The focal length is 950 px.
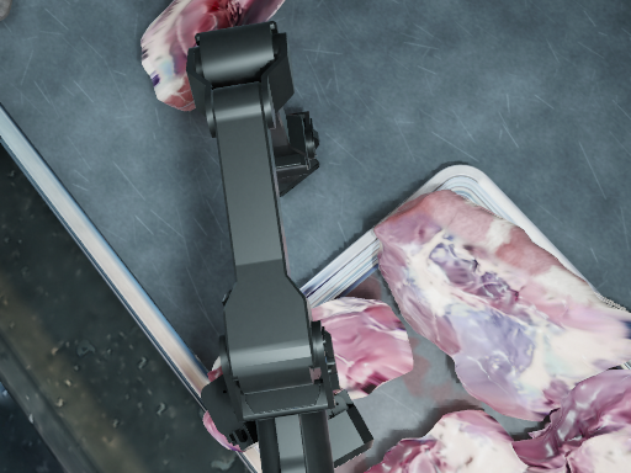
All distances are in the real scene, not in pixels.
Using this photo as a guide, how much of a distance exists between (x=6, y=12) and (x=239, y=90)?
25.53 inches

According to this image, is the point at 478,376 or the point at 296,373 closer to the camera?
the point at 296,373

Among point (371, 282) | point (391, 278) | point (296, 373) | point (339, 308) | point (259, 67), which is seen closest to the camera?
point (296, 373)

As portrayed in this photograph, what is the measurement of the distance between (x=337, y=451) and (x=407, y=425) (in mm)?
257

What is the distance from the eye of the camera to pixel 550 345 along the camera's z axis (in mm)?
971

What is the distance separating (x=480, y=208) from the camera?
101.8 cm

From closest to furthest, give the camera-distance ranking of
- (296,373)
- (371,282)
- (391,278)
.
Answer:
(296,373) → (391,278) → (371,282)

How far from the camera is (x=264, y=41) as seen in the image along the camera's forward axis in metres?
0.769

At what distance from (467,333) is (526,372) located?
0.073 m

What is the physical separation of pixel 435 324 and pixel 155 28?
19.42 inches

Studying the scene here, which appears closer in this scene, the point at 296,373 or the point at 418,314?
the point at 296,373

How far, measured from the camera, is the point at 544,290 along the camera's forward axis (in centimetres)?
97.9

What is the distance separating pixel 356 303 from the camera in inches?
38.04

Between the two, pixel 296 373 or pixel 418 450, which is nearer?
pixel 296 373

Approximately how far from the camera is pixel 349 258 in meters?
1.082

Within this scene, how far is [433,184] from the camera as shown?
1096 mm

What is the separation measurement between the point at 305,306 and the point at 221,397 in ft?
0.630

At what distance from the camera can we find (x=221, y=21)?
109.5 cm

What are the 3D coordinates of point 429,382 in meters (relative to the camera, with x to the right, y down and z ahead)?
(0.130, 0.167, 1.084)

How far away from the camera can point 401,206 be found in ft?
3.419

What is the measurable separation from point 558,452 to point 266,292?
446mm

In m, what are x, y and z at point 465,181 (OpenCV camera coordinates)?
(0.175, -0.064, 1.109)

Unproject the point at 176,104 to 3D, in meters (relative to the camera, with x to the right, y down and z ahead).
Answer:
(-0.163, -0.156, 1.121)
